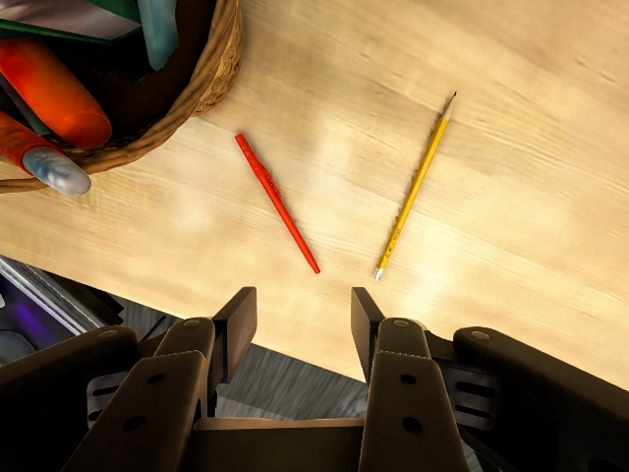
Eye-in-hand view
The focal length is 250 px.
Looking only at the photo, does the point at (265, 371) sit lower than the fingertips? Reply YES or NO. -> YES.
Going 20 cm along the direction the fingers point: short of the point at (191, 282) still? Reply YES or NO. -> NO
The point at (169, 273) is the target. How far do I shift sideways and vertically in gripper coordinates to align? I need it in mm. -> The alignment correction needed for the point at (169, 273) in gripper coordinates is 160 mm left and 25 mm down.
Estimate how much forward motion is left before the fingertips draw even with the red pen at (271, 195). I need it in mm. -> It's 117 mm.
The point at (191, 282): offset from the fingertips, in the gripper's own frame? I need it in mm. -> Move the gripper 137 mm left, 36 mm down and 166 mm forward.
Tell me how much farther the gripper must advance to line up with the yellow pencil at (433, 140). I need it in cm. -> 9.5 cm forward.
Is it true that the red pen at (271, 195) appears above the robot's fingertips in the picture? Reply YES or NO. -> YES.
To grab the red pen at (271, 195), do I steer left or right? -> left
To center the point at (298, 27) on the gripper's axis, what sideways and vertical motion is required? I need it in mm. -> To line the gripper up with the point at (298, 27) in its own frame, it should move 6 mm left and 181 mm up.
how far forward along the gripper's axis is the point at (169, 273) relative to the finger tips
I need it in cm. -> Something like 16.4 cm.
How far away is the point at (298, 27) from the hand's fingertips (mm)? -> Estimated at 200 mm.
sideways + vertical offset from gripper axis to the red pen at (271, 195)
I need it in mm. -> Shift 34 mm left and 61 mm up.
